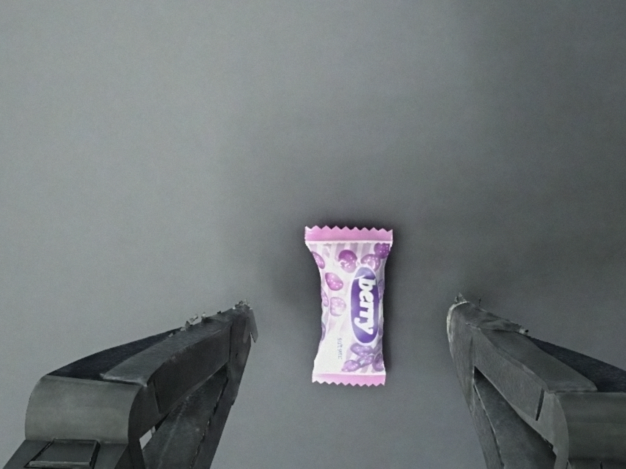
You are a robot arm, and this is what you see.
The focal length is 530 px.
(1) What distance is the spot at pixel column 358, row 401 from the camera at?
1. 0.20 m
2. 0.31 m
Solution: 1. 0.20 m
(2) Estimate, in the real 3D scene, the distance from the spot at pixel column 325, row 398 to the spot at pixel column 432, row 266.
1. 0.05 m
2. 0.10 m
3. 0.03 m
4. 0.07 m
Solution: 4. 0.07 m
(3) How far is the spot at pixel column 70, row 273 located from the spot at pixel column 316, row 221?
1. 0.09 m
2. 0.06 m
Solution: 1. 0.09 m
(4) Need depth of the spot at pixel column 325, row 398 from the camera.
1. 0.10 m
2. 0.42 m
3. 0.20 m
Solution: 3. 0.20 m
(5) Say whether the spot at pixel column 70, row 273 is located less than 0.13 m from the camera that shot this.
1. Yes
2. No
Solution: 2. No
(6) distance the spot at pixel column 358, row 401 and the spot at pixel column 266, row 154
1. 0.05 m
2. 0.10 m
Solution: 2. 0.10 m
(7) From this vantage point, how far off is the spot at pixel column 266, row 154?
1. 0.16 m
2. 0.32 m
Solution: 1. 0.16 m
